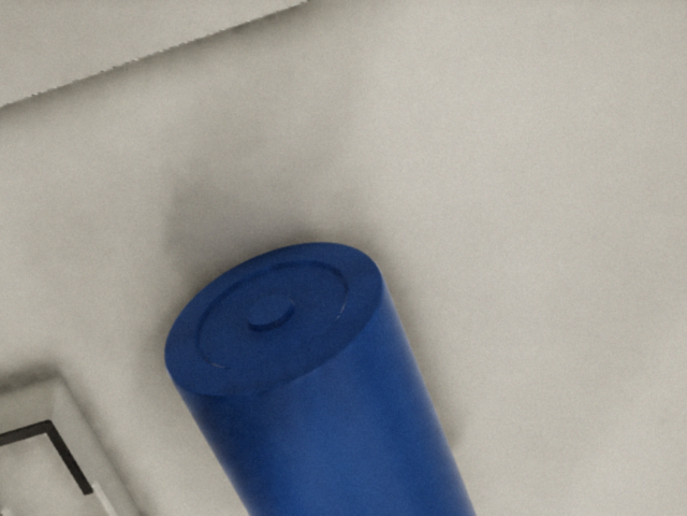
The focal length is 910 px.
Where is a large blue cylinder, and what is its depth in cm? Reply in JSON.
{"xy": [269, 396], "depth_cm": 11.6}
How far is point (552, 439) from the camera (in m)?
0.17
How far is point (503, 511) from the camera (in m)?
0.18
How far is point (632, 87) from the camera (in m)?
0.13
